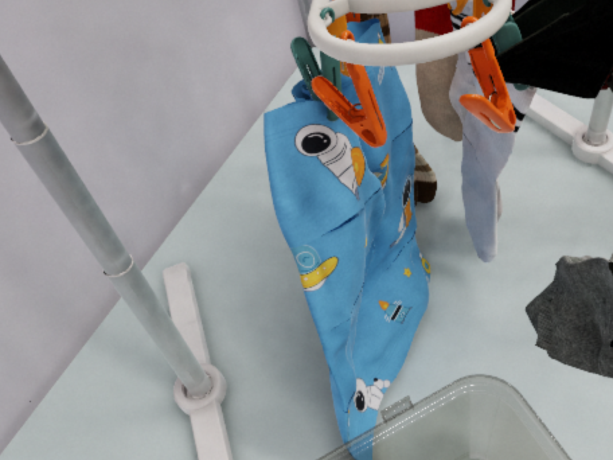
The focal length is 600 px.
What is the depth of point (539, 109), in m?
0.867
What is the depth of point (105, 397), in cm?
67.8
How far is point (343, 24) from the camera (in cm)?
44.3
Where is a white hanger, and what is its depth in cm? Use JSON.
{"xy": [323, 27], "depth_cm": 37.2}
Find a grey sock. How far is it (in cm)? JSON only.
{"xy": [588, 288], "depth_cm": 35.7}
